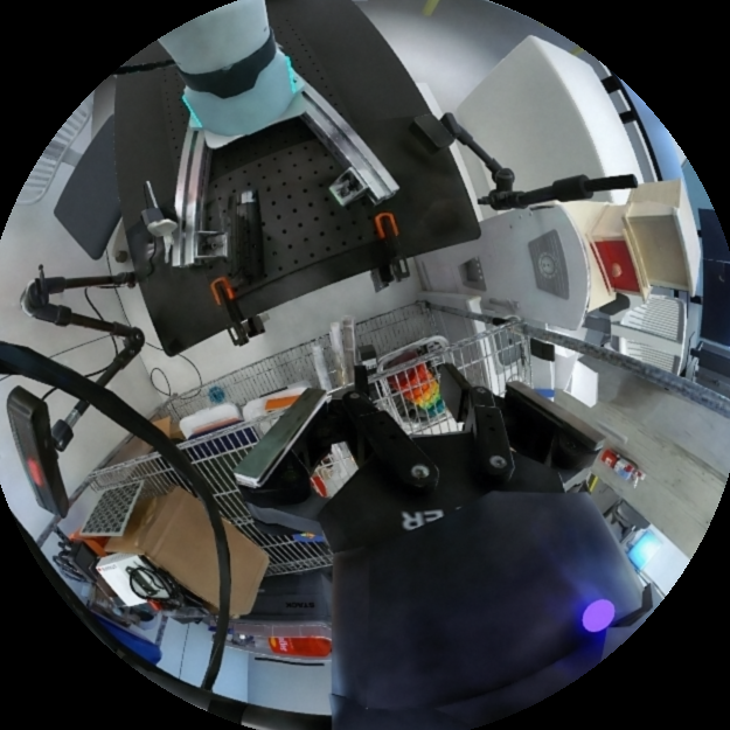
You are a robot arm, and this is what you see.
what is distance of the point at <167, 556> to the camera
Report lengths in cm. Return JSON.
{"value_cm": 34.3}

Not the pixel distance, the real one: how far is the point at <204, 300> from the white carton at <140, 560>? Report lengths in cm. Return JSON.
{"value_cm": 56.4}

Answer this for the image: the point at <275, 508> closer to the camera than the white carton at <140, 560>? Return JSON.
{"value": true}

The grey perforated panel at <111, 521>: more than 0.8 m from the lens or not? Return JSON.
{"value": false}

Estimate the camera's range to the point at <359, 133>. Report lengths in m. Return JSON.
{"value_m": 0.317}

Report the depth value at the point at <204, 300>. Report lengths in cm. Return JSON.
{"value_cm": 36.2}

